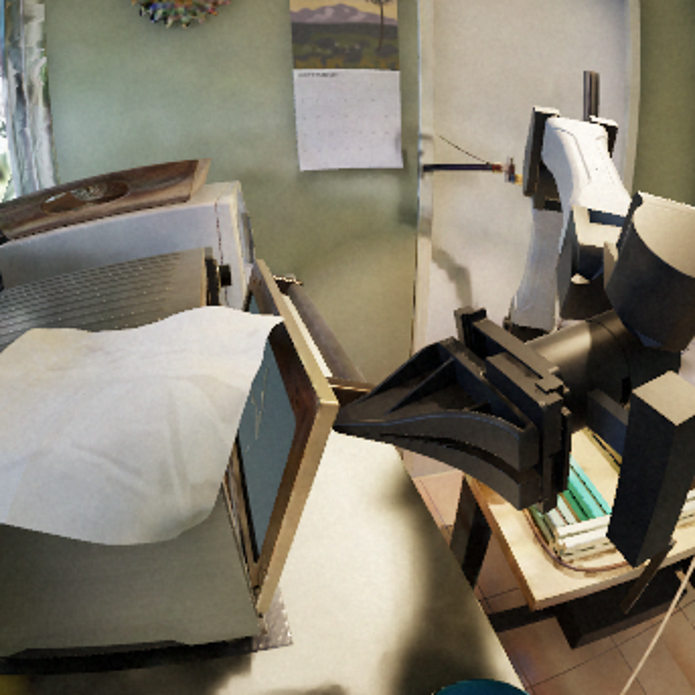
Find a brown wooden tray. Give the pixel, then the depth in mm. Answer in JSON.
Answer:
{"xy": [157, 181], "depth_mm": 620}

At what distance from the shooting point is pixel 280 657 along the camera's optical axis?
0.32m

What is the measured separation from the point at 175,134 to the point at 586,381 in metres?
1.23

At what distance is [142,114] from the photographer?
1.05m

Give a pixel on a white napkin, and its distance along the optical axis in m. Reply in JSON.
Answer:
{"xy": [132, 434], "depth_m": 0.193}

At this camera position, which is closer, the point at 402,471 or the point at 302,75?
the point at 402,471

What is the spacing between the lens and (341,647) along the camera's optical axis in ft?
1.08

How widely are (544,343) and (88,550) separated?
0.968 feet

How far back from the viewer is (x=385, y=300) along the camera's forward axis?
1.48m

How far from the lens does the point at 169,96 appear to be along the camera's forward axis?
41.26 inches

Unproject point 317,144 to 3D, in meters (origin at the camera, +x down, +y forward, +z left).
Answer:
(-0.576, 1.199, 0.079)

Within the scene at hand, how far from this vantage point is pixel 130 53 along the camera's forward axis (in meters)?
0.96

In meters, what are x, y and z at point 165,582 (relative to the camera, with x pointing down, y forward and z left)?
(0.155, 0.258, 0.124)

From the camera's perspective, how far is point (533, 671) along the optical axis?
103.4 centimetres

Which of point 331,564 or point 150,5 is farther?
point 150,5

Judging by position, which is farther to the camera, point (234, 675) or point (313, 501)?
point (313, 501)

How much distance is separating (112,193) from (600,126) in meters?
0.76

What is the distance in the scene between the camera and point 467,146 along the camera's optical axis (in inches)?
52.40

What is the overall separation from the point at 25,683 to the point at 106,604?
17.1 centimetres
